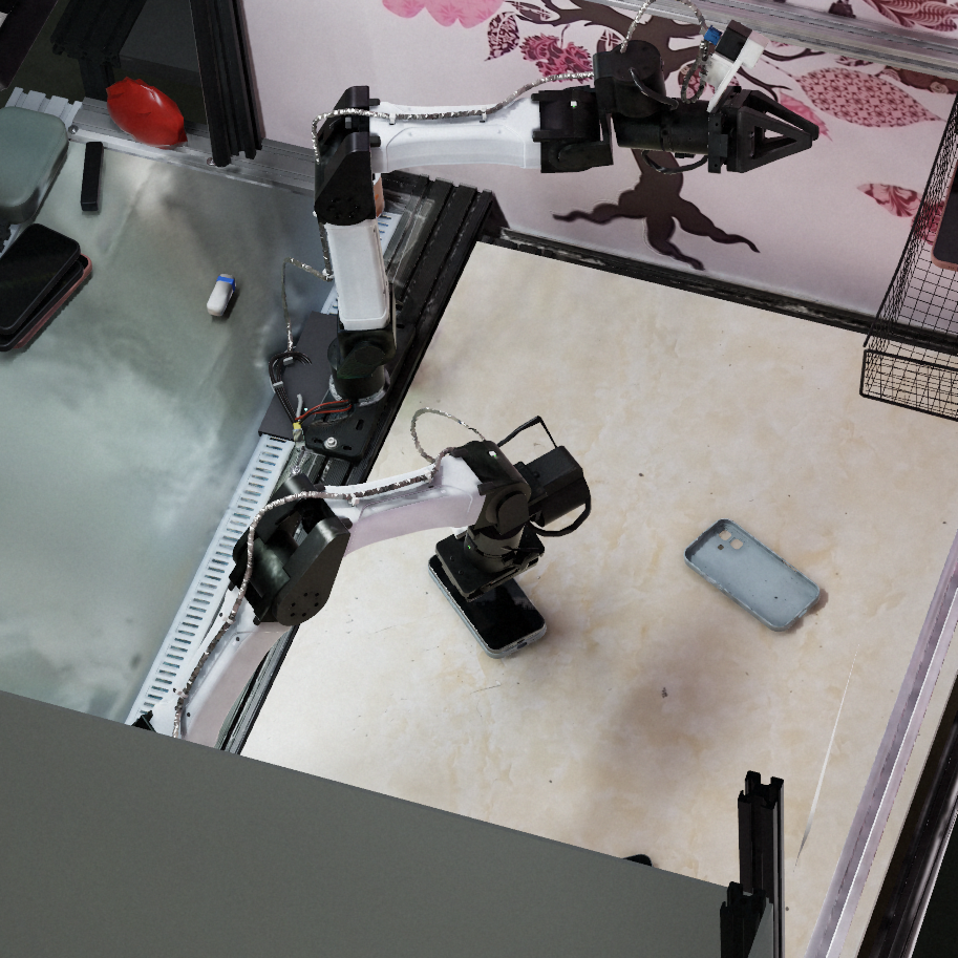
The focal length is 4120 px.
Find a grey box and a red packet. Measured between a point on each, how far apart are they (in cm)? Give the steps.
Grey box: pixel (14, 153), depth ~ 488.9 cm
Red packet: pixel (160, 114), depth ~ 487.6 cm
Offset across the image ~ 18.0 cm
Depth offset = 488.9 - 487.6 = 1.3 cm
Distance = sqrt(offset across the image**2 + depth offset**2) = sqrt(18.0**2 + 1.3**2) = 18.0 cm
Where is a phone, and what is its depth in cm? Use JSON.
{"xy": [3, 300], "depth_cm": 477.1}
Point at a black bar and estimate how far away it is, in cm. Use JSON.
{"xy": [85, 201], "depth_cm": 487.2}
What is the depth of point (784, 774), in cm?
437.3
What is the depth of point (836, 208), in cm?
465.8
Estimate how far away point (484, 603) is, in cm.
450.6
